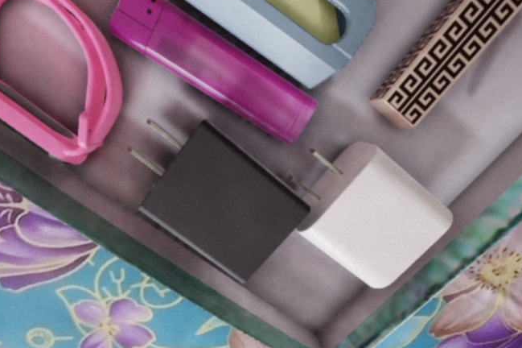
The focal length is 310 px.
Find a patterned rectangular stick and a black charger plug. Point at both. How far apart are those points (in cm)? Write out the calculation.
Patterned rectangular stick: pixel (443, 54), depth ≈ 11.3 cm
Black charger plug: pixel (186, 200), depth ≈ 11.2 cm
Offset in the image plane ≈ 10.7 cm
Depth offset = 11.3 − 11.2 = 0.1 cm
Straight-line distance = √(offset in the image plane² + depth offset²) = √(10.7² + 0.1²) = 10.7 cm
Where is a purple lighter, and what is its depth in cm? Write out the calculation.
Position in the image: (239, 78)
Opposite edges: (118, 2), (303, 127)
Size in the image = √((303 − 118)² + (127 − 2)²) = 223 px
Physical size ≈ 8.0 cm
Distance = focal length × physical size / size in the image = 310 × 8.0 / 223 = 11.1 cm
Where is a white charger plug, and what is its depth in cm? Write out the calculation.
Position in the image: (355, 200)
Opposite edges: (321, 175), (417, 259)
Size in the image = √((417 − 321)² + (259 − 175)²) = 128 px
Physical size ≈ 4.9 cm
Distance = focal length × physical size / size in the image = 310 × 4.9 / 128 = 11.9 cm
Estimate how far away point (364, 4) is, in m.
0.102
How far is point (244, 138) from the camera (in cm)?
13.4
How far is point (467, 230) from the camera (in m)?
0.129
